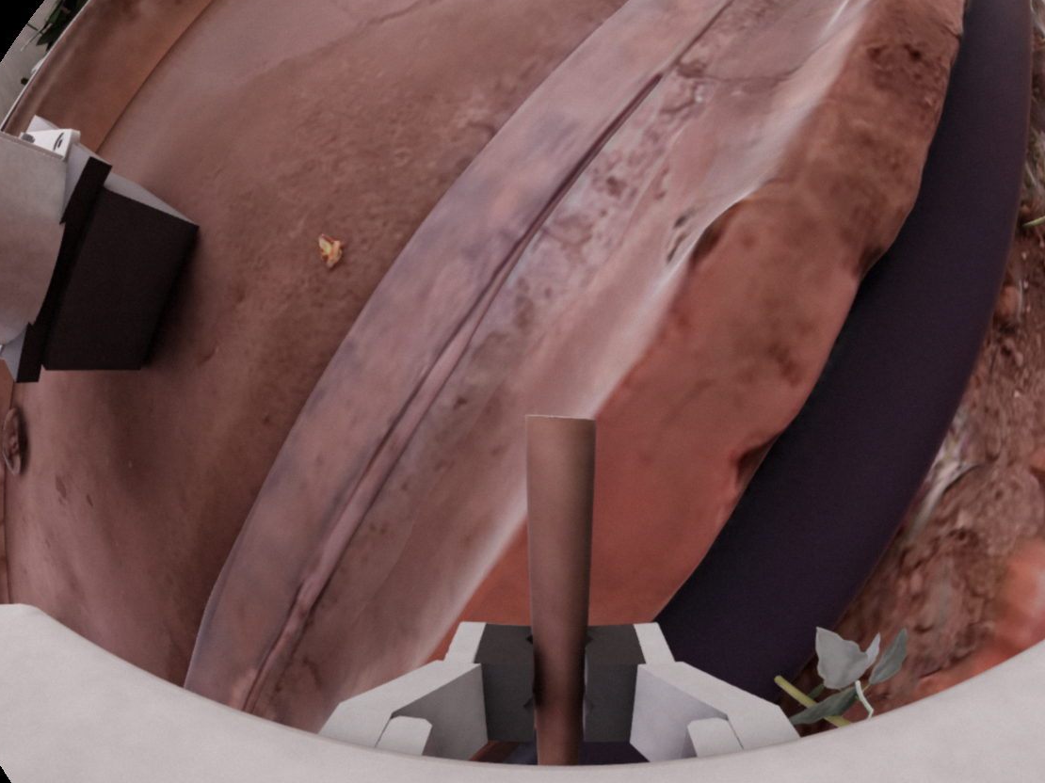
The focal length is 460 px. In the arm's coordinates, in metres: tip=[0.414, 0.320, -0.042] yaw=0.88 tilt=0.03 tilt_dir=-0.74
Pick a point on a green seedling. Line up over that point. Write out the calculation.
Green seedling: pixel (1042, 221)
Spot straight below the gripper: (559, 578)
Gap right in the image ≈ 0.308 m
Gap up in the image ≈ 0.172 m
Image right, in the arm's axes = (cos(yaw), sin(yaw)) = (cos(0.88), sin(0.88)) = (0.637, 0.771)
Image up, in the arm's axes = (-sin(yaw), cos(yaw)) = (-0.771, 0.637)
Move = gap right * image right + gap up * image up = 0.308 * (0.637, 0.771) + 0.172 * (-0.771, 0.637) = (0.064, 0.347) m
Target = tip + move = (0.414, 0.320) + (0.064, 0.347) = (0.478, 0.667) m
Distance to move = sqrt(0.064^2 + 0.347^2) = 0.353 m
Lined up already (within 0.02 m)? 0.353 >= 0.02, so no
